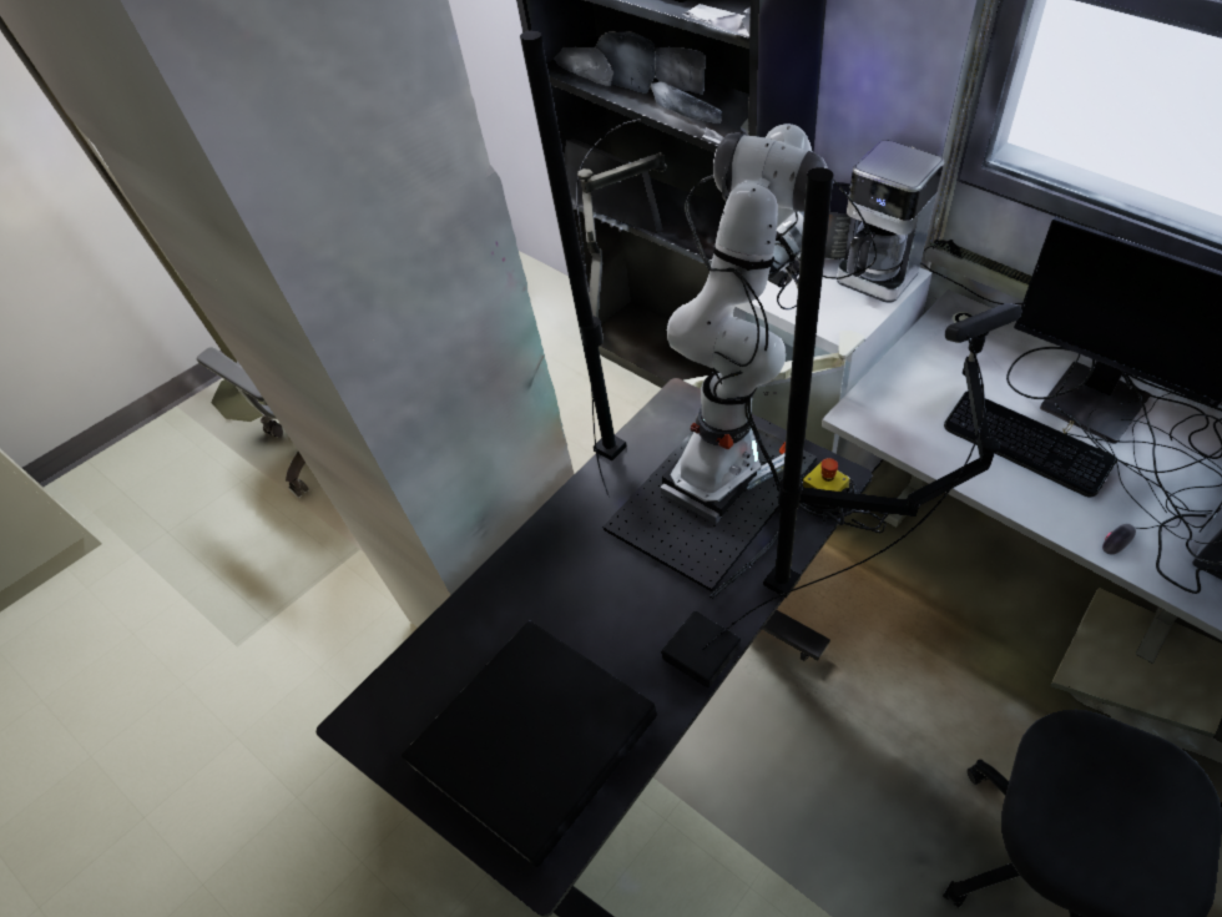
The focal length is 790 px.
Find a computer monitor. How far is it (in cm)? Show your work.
Position in the image: (1111, 311)
Edges: (1109, 440), (1171, 254)
Apparent size = sqrt((1171 - 1109)^2 + (440 - 254)^2) = 196 px
Real size: about 52.8 cm
Depth = focal length * real size / apparent size = 790 * 52.8 / 196 = 212.8 cm
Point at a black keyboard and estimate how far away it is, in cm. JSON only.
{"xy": [1063, 457], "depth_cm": 216.1}
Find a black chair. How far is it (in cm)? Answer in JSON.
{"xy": [1151, 868], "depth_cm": 177.3}
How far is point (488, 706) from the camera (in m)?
1.510
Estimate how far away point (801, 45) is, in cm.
216.1
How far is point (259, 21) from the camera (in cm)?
106.2
